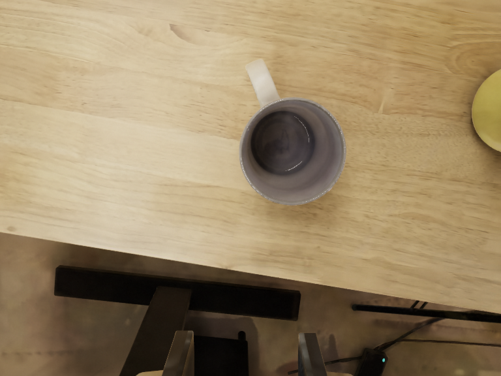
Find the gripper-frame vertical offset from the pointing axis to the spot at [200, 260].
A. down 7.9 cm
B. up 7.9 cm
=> A
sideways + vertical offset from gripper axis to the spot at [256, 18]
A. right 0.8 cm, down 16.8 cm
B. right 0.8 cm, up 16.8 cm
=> B
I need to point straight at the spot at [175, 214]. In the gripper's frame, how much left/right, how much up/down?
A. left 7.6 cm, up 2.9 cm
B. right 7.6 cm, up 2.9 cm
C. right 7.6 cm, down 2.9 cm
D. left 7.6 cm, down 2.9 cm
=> D
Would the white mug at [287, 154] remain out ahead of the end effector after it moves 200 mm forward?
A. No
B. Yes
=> B
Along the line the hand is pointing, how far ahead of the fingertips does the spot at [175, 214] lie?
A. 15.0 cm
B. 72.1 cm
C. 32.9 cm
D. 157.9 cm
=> C
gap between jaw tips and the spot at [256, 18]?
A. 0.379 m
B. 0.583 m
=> A
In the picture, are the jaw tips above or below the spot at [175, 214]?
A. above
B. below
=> B
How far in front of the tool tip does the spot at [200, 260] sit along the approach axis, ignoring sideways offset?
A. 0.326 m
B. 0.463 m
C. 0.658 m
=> A
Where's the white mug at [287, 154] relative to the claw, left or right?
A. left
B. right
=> B
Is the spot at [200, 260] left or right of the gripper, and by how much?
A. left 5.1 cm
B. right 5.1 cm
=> A
